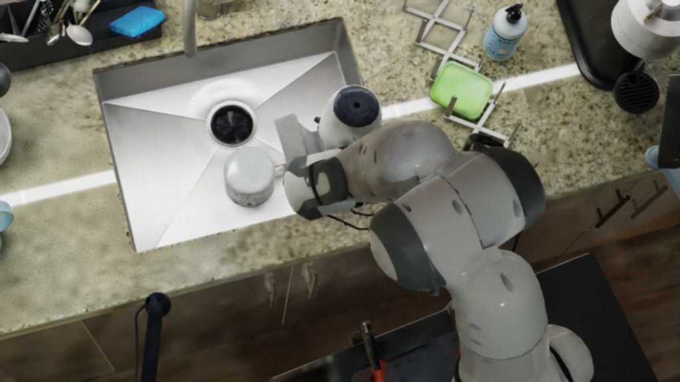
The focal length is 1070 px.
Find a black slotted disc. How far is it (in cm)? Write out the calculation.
Position in the image: (644, 96)
Edge pixels: (617, 80), (655, 105)
Size in pixels = √((655 - 617)² + (105 - 80)²) = 45 px
Actual size ≈ 8.7 cm
Depth = focal length × actual size / size in pixels = 1070 × 8.7 / 45 = 206.9 cm
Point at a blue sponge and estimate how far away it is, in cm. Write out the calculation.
Position in the image: (135, 28)
Edge pixels: (116, 35), (159, 10)
Size in pixels = √((159 - 116)² + (35 - 10)²) = 50 px
Actual size ≈ 9.9 cm
Depth = focal length × actual size / size in pixels = 1070 × 9.9 / 50 = 211.9 cm
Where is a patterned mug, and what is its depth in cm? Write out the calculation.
Position in the image: (251, 186)
Edge pixels: (240, 205), (261, 149)
Size in pixels = √((261 - 240)² + (205 - 149)²) = 60 px
Actual size ≈ 12.6 cm
Depth = focal length × actual size / size in pixels = 1070 × 12.6 / 60 = 224.7 cm
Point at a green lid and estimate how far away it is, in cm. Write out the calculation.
Position in the image: (468, 101)
Edge pixels: (436, 77), (487, 103)
Size in pixels = √((487 - 436)² + (103 - 77)²) = 57 px
Actual size ≈ 11.4 cm
Depth = focal length × actual size / size in pixels = 1070 × 11.4 / 57 = 214.0 cm
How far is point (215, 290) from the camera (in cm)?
216.2
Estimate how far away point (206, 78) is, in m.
2.26
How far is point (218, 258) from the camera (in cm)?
198.1
